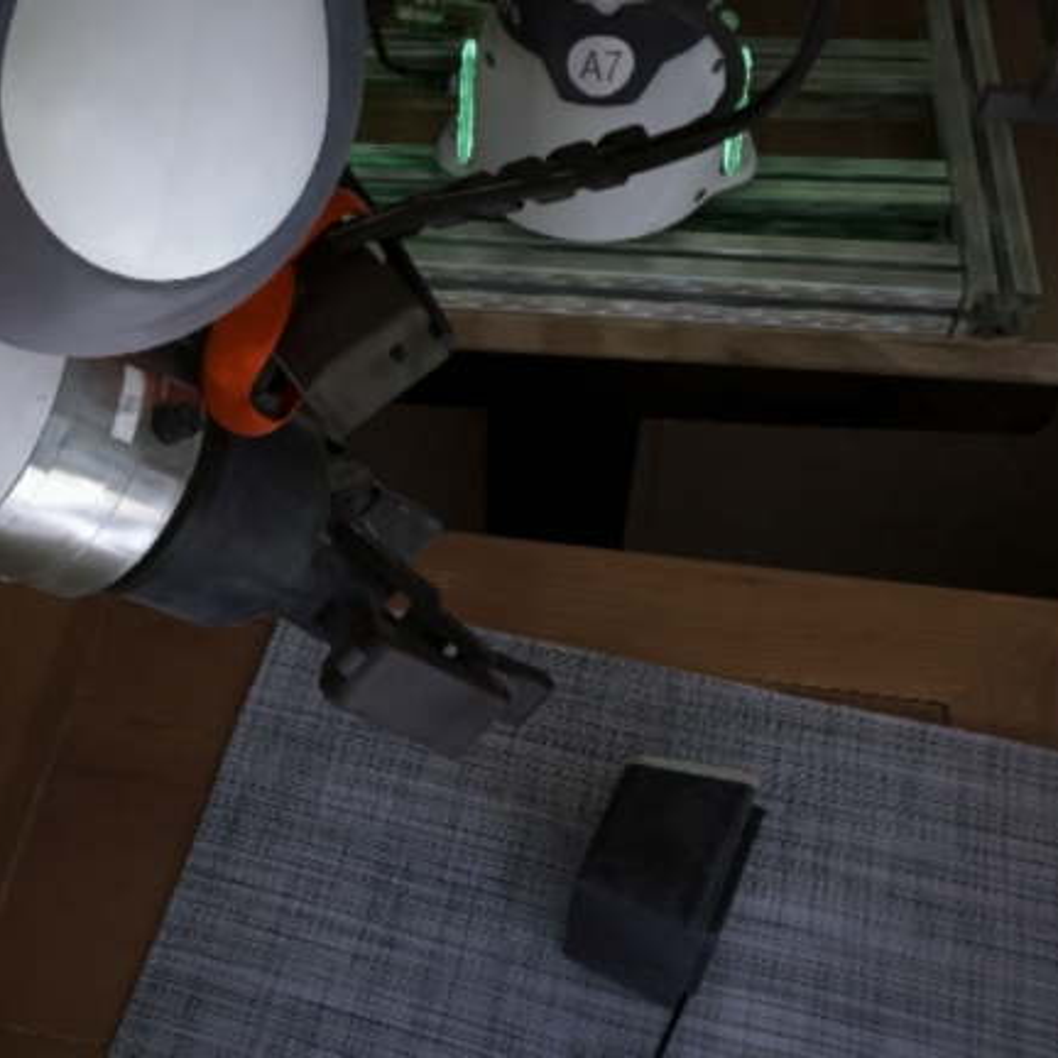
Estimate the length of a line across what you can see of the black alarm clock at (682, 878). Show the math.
Physical size ~ 6.6 cm
Endpoints: (590, 844), (734, 898)
Size in pixels = sqrt((734 - 590)**2 + (898 - 844)**2) = 154 px
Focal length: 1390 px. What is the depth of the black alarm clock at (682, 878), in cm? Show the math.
Depth = focal length * physical size / size in pixels = 1390 * 6.6 / 154 = 59.6 cm
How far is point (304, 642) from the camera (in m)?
0.805
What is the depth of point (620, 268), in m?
0.788
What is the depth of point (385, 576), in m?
0.442
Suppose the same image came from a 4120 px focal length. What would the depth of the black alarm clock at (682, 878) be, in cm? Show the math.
Depth = focal length * physical size / size in pixels = 4120 * 6.6 / 154 = 176.6 cm
